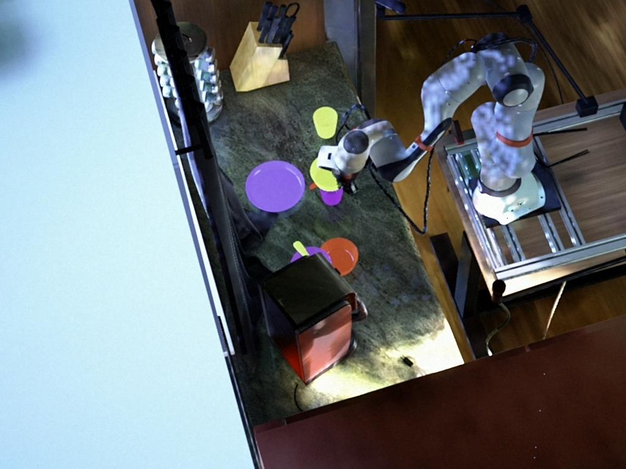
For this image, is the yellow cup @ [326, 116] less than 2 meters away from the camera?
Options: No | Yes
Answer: No
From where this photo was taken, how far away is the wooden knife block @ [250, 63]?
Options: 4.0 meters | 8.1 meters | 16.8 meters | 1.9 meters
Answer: 4.0 meters
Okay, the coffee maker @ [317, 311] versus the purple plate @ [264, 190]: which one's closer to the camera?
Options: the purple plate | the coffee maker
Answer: the coffee maker
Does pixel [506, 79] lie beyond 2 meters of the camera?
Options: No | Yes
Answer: Yes
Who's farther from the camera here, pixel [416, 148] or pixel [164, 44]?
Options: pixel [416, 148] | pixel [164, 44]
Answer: pixel [416, 148]
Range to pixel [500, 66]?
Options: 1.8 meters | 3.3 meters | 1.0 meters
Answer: 3.3 meters
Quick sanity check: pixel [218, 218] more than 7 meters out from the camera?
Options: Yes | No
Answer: No
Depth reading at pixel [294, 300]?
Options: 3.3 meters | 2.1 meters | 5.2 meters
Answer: 3.3 meters
